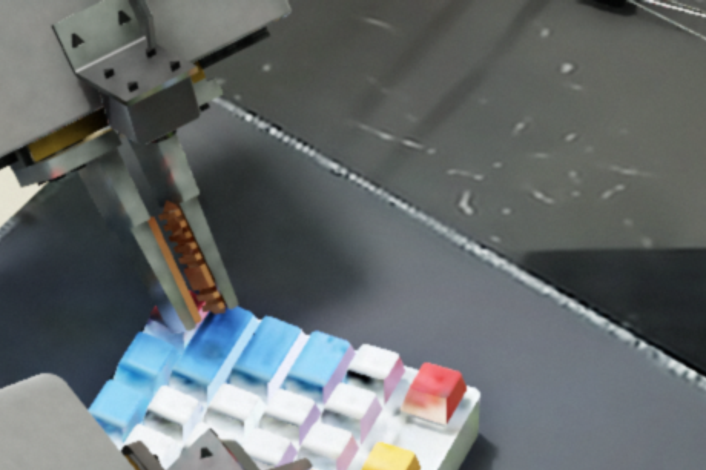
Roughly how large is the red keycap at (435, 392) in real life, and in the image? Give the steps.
True size ≈ 1.8 cm
Opposite edges: (425, 417), (446, 368)
Apparent size = √((446 − 425)² + (417 − 368)²) = 53 px
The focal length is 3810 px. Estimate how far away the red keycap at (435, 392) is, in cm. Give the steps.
Distance from the camera = focal length × true size ÷ apparent size = 3810 × 1.8 ÷ 53 = 129.4 cm
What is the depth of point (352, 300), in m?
1.324
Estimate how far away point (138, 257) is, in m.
1.266
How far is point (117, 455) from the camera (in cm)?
114.2
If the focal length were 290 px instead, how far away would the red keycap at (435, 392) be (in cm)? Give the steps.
Distance from the camera = focal length × true size ÷ apparent size = 290 × 1.8 ÷ 53 = 9.8 cm
